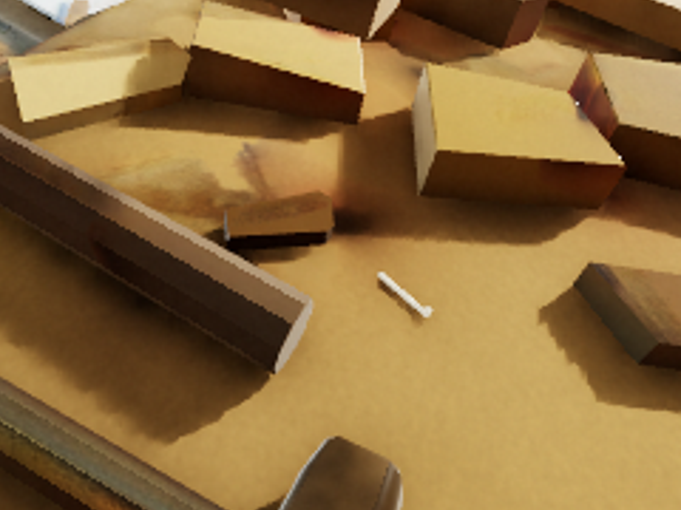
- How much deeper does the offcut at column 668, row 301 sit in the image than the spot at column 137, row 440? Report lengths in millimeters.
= 71
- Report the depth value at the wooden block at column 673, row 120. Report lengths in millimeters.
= 382
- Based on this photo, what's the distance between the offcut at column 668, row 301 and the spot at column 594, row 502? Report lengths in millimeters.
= 107
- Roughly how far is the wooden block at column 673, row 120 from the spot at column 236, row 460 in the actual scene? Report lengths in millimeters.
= 336
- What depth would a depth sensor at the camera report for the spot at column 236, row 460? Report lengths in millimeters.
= 243
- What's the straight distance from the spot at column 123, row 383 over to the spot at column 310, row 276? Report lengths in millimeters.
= 101
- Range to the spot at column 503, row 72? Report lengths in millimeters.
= 460
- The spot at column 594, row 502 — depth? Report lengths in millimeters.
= 264
